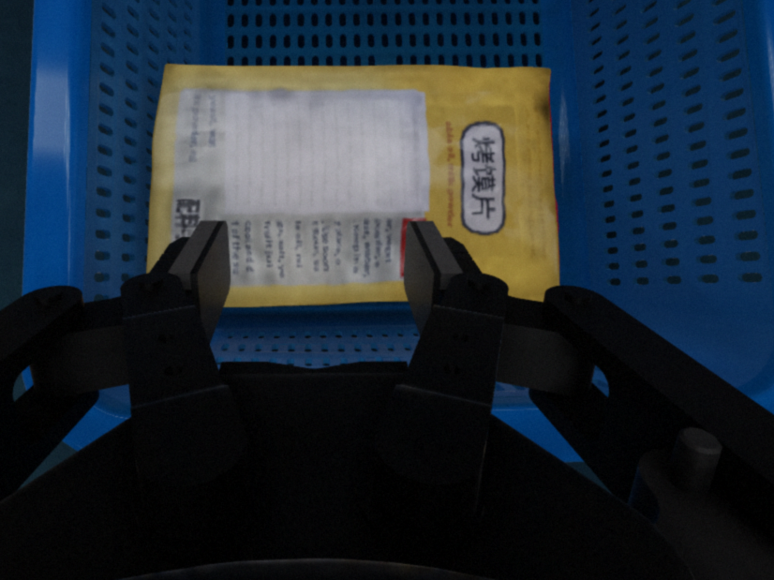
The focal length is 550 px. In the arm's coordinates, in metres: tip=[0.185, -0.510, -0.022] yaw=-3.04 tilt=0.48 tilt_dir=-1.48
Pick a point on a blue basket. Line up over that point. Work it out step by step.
Blue basket: pixel (773, 346)
Spot straight below the gripper: (318, 265)
Offset right in the image ≈ 0.154 m
Offset up in the image ≈ -0.030 m
Image right, in the arm's axes = (cos(yaw), sin(yaw)) = (cos(-3.04), sin(-3.04)) = (-0.995, -0.101)
Image up, in the arm's axes = (-sin(yaw), cos(yaw)) = (0.101, -0.995)
Move = offset right * image right + offset up * image up = 0.154 * (-0.995, -0.101) + (-0.030) * (0.101, -0.995) = (-0.156, 0.014) m
Target = tip + move = (0.185, -0.510) + (-0.156, 0.014) = (0.029, -0.496) m
Length of the move = sqrt((-0.156)^2 + 0.014^2) = 0.157 m
Already lined up (within 0.02 m)? 0.157 >= 0.02, so no
